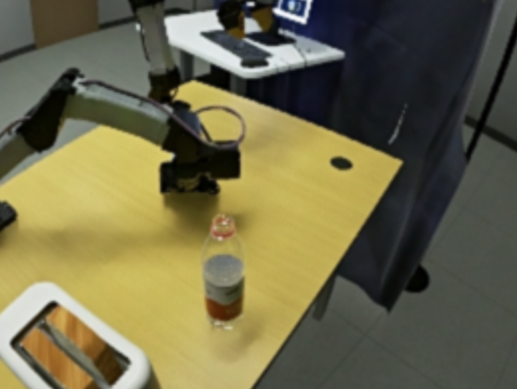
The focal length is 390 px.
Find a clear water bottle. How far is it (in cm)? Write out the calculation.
Location: (219, 273)
Edge pixels: (202, 271), (243, 271)
Apparent size = 243 − 202 = 41 px
True size ≈ 5.6 cm
Distance = focal length × true size / apparent size = 390 × 5.6 / 41 = 53.3 cm
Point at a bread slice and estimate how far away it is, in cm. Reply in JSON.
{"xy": [39, 343], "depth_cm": 33.9}
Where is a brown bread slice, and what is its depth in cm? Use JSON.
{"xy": [71, 331], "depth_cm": 34.6}
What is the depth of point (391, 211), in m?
1.56
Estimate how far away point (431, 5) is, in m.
1.11
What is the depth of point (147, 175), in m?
0.88
